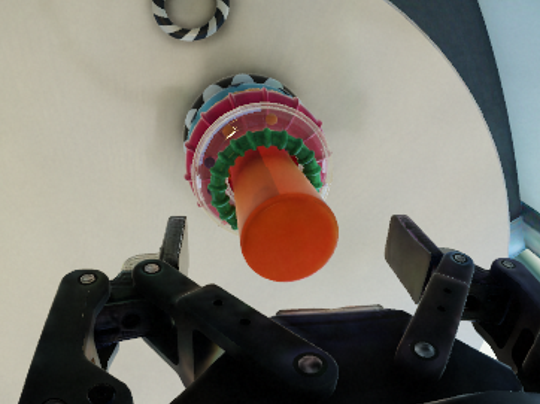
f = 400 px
Which side would I find the green ring seen at <297, 145> on relative to my fingers, left or right? Use a full sentence.
Answer: Relative to the end effector, the green ring seen at <297, 145> falls on the right.
Is the point at <5, 342> left or right of the gripper, and by how much, in cm? Use a full sentence.
Answer: Seen from the wrist camera, the point at <5, 342> is offset from the fingertips by 30.1 centimetres left.
What's the approach-axis offset to the green ring seen at <297, 145> from the fingertips, in cm? Use a full sentence.
Answer: The axial distance from the jaws to the green ring seen at <297, 145> is 4.2 centimetres.
Distance and direction, both horizontal and vertical, from the gripper's aim to the point at <26, 349>, in cm? Use a full sentence.
Answer: In its own frame, the gripper should go toward the point at <26, 349> by 27.3 centimetres left and 25.7 centimetres down.
Approach-axis distance from fingertips to the point at <26, 349>, please. Measure in cm. Use a full sentence.
Answer: Only counting the approach direction, the point at <26, 349> is forward of the fingertip plane by 17.4 centimetres.
